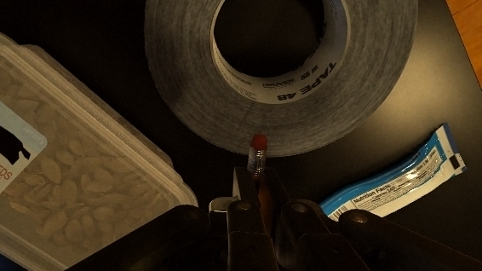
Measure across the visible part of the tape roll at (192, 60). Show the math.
Actual size ≈ 15.5 cm
Opposite edges: (144, 42), (413, 42)
Size in the image = 413 − 144 = 269 px
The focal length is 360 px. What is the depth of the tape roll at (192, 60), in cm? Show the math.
Depth = focal length × actual size ÷ size in the image = 360 × 15.5 ÷ 269 = 20.7 cm
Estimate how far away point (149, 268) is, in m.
0.097
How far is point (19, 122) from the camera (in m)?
0.212
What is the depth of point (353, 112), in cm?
22.4
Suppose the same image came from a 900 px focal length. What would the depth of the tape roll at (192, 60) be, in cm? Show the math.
Depth = focal length × actual size ÷ size in the image = 900 × 15.5 ÷ 269 = 51.9 cm
